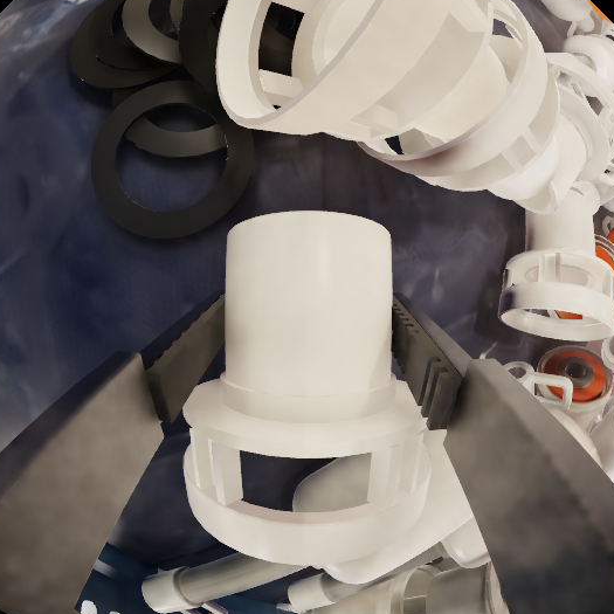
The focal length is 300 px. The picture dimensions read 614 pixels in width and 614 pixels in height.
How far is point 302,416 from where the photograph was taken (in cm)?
6.5

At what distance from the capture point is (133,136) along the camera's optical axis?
87mm

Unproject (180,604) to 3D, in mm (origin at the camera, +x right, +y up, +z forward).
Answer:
(-75, -177, 100)

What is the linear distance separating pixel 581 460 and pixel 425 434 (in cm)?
10.9

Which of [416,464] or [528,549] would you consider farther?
[416,464]

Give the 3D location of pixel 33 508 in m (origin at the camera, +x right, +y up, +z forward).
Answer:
(-0.030, -0.022, 0.017)

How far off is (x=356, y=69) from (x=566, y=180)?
0.145m

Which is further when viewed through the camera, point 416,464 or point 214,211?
point 214,211

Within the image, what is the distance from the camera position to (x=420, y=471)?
0.235 feet

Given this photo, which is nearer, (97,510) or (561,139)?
(97,510)

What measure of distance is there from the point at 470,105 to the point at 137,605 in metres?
0.325

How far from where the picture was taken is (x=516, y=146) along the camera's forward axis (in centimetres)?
6.8

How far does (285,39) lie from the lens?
0.087 metres

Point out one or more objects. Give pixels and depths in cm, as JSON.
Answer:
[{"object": "black rubber ring", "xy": [192, 56], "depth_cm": 7.1}, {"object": "white plastic fitting", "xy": [288, 397], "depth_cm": 6.6}]

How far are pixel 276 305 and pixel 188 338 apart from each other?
22 millimetres

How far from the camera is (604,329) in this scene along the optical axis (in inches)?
4.76

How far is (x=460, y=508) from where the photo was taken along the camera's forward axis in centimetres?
9.7

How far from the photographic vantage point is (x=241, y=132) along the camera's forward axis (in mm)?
99
